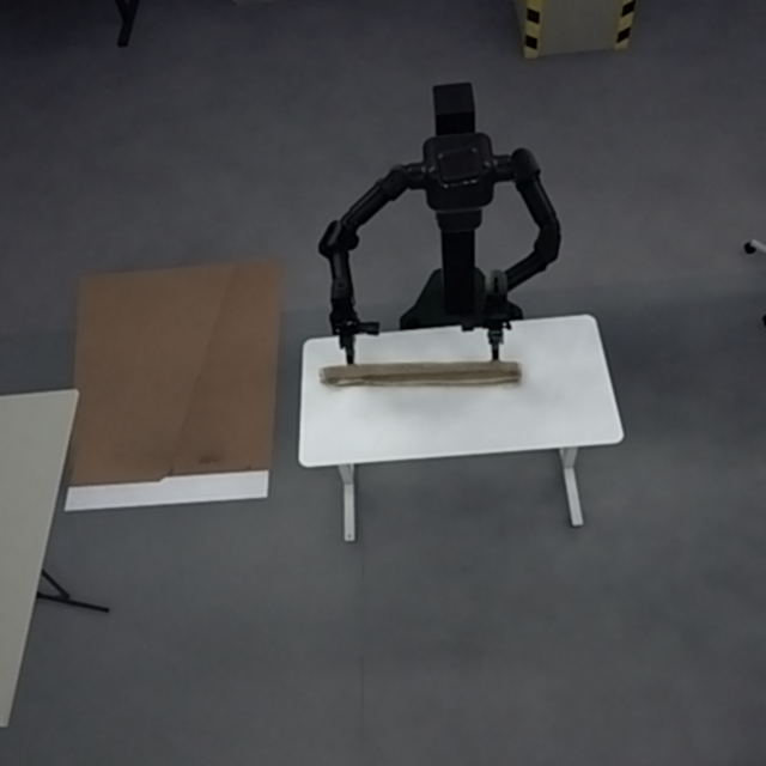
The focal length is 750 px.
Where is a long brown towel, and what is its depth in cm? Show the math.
Location: (457, 378)
Edges: (320, 377), (521, 372)
Size in pixels = √((521 - 320)² + (377 - 372)²) = 201 px
True size ≈ 78.1 cm
Distance = focal length · true size / size in pixels = 750 · 78.1 / 201 = 291.4 cm
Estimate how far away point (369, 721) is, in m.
3.024
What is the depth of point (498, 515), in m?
3.450
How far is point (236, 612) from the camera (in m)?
3.319
